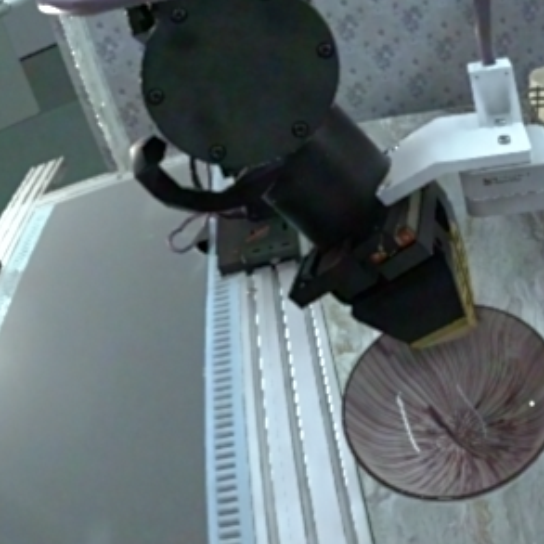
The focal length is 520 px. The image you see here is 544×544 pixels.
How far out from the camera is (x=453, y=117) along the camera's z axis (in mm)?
228

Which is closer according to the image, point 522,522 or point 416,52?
point 522,522

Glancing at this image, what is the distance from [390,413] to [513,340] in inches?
3.19

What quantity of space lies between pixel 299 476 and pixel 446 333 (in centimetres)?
22.4

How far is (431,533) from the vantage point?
33.3 centimetres

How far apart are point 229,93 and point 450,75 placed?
866 mm

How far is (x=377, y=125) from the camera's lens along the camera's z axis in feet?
2.790

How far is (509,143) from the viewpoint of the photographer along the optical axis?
188 millimetres

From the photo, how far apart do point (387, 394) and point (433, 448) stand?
0.041 metres

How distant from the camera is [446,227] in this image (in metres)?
0.249

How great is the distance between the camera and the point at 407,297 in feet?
0.788

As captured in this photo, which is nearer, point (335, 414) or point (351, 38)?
point (335, 414)

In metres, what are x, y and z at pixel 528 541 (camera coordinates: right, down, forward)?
(0.183, 0.195, 0.305)

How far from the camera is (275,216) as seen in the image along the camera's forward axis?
643 mm

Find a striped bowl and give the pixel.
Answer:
[509,388]

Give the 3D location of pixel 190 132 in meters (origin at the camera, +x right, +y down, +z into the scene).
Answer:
(-0.024, -0.040, 0.143)

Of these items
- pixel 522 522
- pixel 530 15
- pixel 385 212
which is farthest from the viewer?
pixel 530 15

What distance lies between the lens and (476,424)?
0.872 ft
